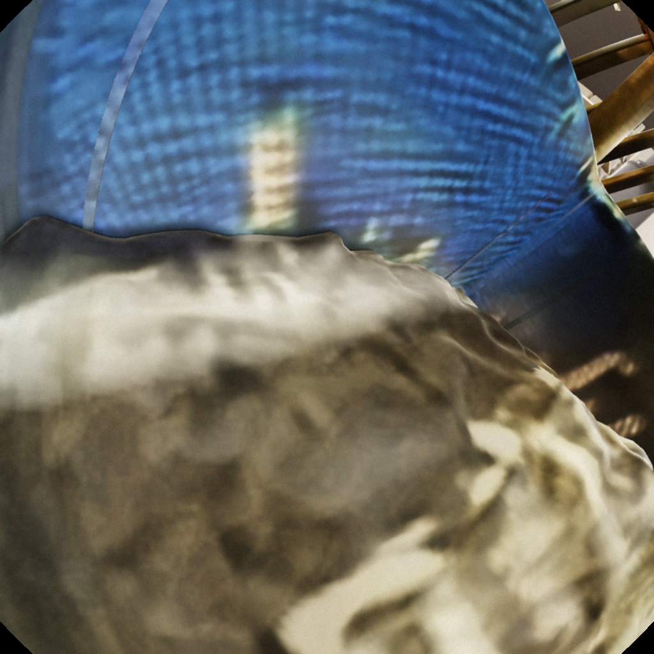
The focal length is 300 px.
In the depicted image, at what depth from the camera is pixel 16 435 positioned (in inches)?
1.89

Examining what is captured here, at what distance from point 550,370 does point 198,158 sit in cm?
21.2

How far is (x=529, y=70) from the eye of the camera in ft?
0.25

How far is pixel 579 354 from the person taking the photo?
16.6 cm

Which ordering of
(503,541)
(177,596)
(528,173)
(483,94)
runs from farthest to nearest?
(528,173) → (483,94) → (503,541) → (177,596)

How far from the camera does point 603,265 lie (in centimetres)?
15.5

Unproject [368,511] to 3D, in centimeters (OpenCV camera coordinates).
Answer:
(1.1, 4.8, 6.8)

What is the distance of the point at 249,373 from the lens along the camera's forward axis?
8.9cm

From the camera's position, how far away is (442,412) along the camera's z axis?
8.9 cm

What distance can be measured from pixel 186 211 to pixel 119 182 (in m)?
0.03

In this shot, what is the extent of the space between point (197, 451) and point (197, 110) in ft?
0.33

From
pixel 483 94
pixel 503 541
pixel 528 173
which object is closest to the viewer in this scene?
pixel 503 541

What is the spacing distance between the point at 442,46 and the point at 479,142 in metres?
0.05

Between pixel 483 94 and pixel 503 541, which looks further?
pixel 483 94

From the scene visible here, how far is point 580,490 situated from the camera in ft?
0.22

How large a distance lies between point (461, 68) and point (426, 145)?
38mm

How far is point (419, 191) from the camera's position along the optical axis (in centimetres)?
13.1

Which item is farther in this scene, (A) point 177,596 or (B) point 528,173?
(B) point 528,173

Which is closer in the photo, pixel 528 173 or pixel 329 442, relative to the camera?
pixel 329 442

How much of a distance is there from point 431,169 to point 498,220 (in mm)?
77

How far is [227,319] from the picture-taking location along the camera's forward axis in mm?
96

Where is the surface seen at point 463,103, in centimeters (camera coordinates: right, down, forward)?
(5.6, -9.1, 9.1)

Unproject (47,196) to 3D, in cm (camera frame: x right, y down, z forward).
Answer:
(-10.3, -4.8, 7.0)
